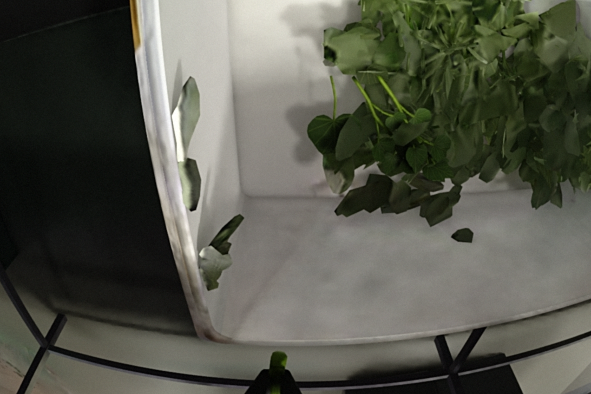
what in-plane offset gets the end effector aligned with the green sprig at x=433, y=169 in the wrist cam view
Measure in m.
0.219 right, then 0.024 up
If the end effector wanted to touch the green leaf at x=323, y=131, how should it shift along each of its own axes? Measure in m.
0.055 right, then 0.079 up, then 0.364 forward
Tell me the distance from the viewpoint to the green sprig at x=433, y=169. Measure in m. Just the number.
0.492
